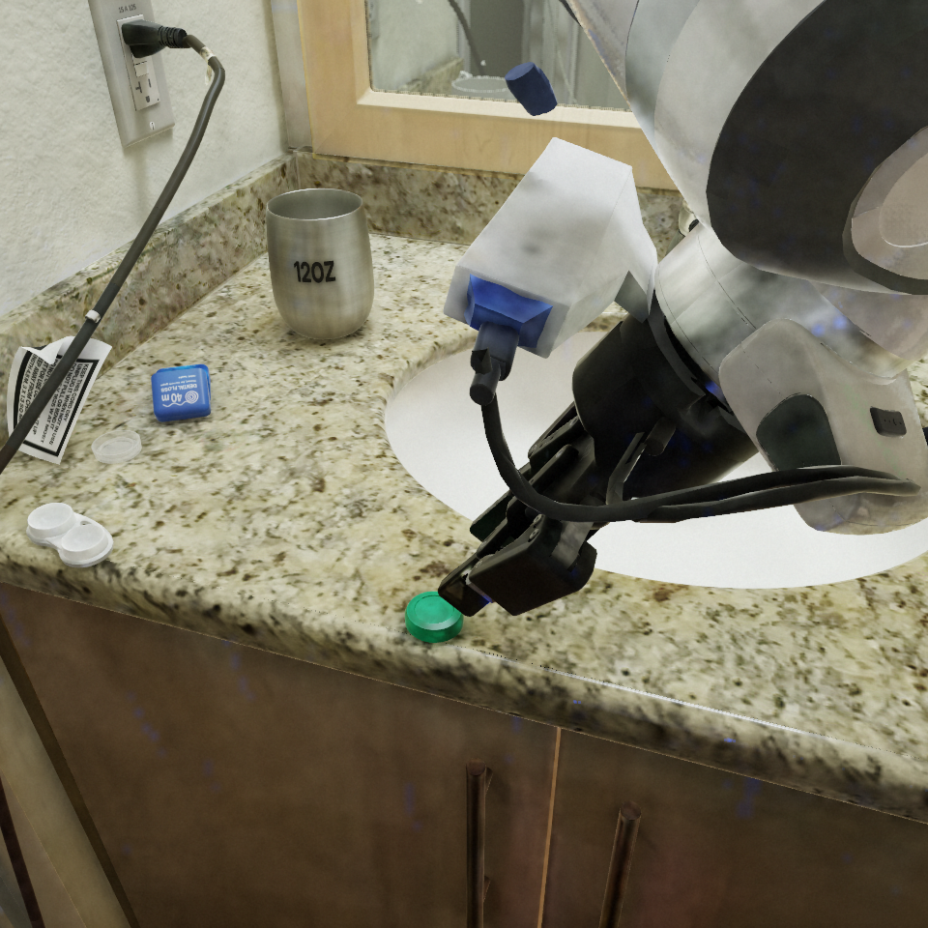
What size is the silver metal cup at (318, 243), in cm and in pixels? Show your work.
True span: about 12.9 cm
Edges: (312, 188), (329, 339)
Span in the image = sqrt((329 - 312)^2 + (339 - 188)^2) = 152 px
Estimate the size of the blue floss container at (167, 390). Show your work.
True span: about 4.1 cm
Edges: (152, 396), (210, 389)
Span in the image = sqrt((210 - 152)^2 + (396 - 389)^2) = 58 px
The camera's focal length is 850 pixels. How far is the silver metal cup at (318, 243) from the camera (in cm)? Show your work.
Depth = focal length * true span / span in the image = 850 * 12.9 / 152 = 72.1 cm
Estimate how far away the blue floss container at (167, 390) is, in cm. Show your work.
Depth = focal length * true span / span in the image = 850 * 4.1 / 58 = 60.1 cm
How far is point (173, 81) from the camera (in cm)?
73.6
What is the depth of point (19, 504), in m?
0.555
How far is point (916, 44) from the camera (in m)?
0.161
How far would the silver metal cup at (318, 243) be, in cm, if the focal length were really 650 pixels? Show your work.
Depth = focal length * true span / span in the image = 650 * 12.9 / 152 = 55.2 cm
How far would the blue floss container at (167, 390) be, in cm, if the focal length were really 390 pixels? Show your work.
Depth = focal length * true span / span in the image = 390 * 4.1 / 58 = 27.6 cm
